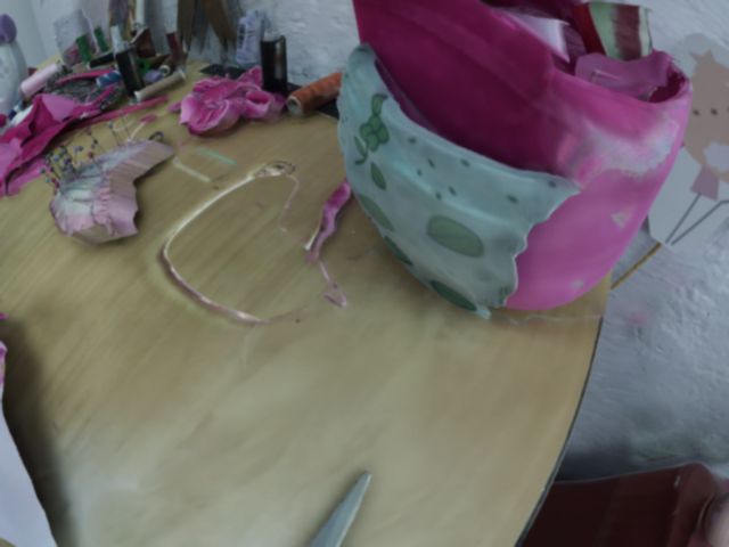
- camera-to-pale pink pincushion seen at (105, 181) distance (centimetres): 16
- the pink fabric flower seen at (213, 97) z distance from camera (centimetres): 22
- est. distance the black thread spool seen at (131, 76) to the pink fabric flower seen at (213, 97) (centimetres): 12
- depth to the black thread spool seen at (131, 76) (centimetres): 22
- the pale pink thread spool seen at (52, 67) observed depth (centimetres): 22
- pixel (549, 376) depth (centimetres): 14
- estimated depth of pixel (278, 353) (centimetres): 14
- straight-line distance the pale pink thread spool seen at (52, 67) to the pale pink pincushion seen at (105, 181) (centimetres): 29
